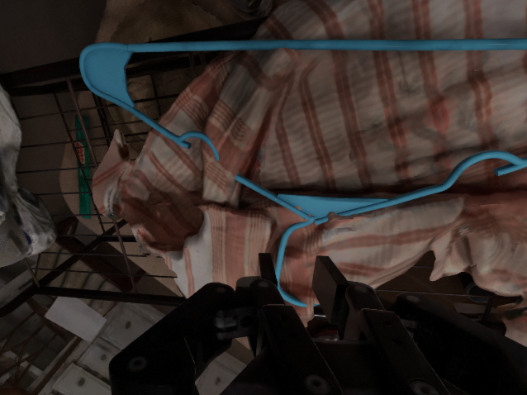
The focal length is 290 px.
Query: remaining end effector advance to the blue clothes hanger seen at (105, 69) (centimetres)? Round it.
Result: Roughly 12cm
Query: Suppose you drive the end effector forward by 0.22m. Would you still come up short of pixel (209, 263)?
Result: No
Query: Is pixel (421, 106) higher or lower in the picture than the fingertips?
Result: Higher
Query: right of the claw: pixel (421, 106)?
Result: Yes
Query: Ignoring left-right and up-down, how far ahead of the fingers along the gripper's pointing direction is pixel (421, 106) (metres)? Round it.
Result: Roughly 0.09m
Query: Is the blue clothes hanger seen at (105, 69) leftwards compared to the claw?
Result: Yes
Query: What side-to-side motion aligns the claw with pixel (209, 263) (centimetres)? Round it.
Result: 6cm to the left
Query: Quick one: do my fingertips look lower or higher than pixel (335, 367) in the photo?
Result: Higher
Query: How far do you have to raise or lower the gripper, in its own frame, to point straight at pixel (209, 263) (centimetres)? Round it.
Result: 6cm down
